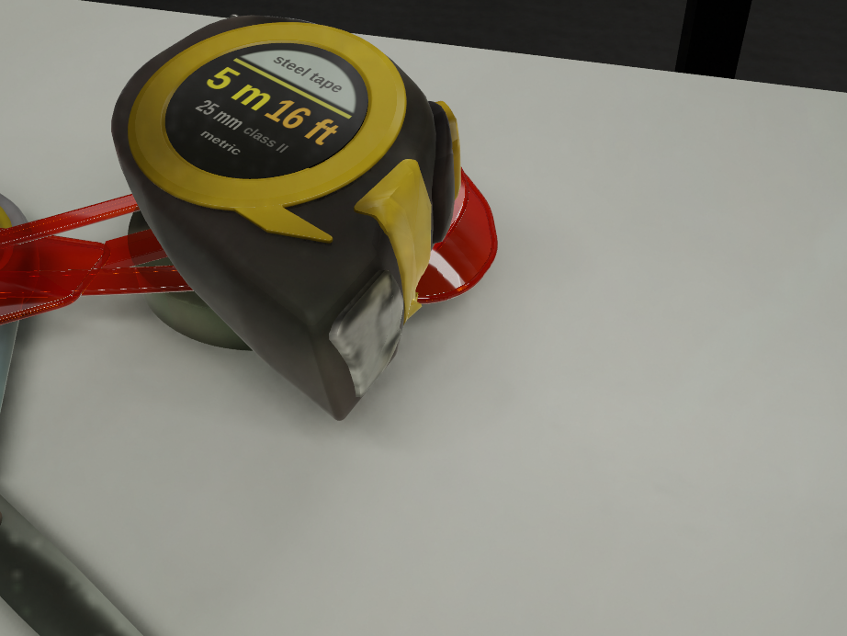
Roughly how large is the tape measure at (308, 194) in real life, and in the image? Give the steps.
True size ~ 7.8 cm
Edges: (146, 62), (417, 283)
Size in the image = sqrt((417 - 146)**2 + (283 - 62)**2) = 350 px
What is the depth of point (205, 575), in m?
0.198
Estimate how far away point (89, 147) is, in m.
0.313
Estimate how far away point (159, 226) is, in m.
0.203
